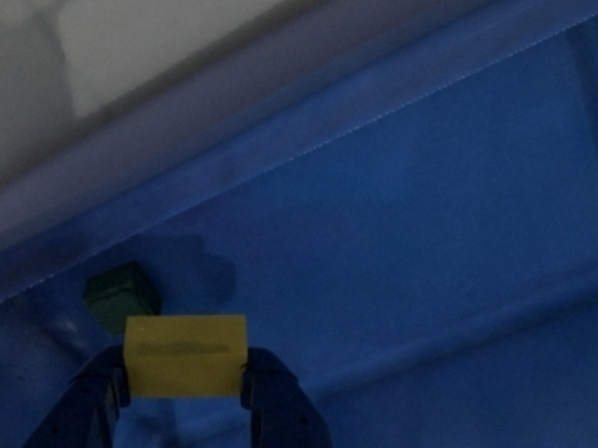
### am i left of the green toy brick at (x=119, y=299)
Nope.

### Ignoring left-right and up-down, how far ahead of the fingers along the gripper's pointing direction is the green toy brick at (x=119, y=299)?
Approx. 3 centimetres.

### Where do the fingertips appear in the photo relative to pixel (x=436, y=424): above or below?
Above.

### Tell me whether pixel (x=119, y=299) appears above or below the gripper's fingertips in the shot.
Above.

